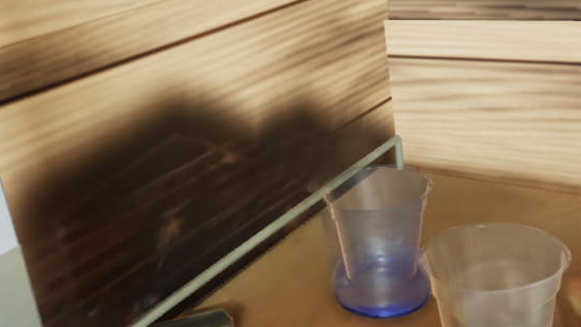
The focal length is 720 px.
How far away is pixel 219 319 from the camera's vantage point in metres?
0.40

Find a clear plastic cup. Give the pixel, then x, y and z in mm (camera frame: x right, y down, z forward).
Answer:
[503, 295], at (88, 55, 305)

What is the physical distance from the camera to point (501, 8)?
0.66 meters

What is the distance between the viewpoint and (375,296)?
16.55 inches

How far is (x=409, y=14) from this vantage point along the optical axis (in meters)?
0.72

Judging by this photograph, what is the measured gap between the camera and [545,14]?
641 millimetres
